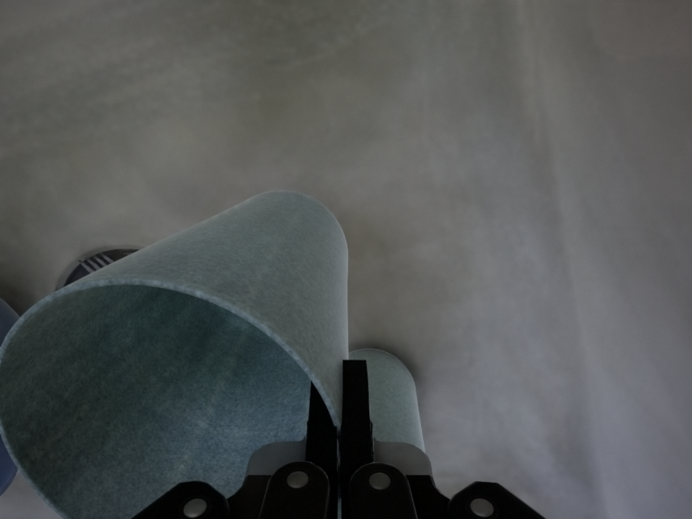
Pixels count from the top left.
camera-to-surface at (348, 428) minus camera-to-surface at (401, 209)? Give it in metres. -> -0.179
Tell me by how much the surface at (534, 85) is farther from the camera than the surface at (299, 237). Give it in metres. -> 0.047
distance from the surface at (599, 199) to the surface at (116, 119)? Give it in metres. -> 0.243
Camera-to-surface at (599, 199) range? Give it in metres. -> 0.189
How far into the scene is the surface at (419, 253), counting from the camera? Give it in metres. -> 0.310
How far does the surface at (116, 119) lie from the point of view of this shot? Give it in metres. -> 0.298
